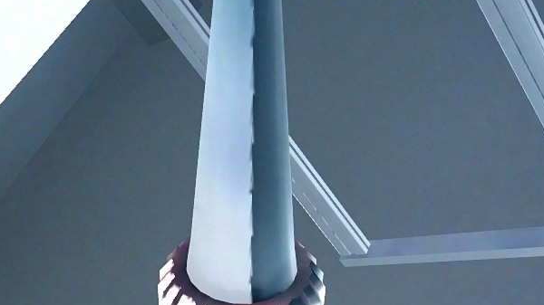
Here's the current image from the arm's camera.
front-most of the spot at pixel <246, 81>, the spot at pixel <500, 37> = spot at pixel <246, 81>
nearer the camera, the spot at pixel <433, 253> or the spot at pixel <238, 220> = spot at pixel <238, 220>
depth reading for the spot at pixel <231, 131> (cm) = 7
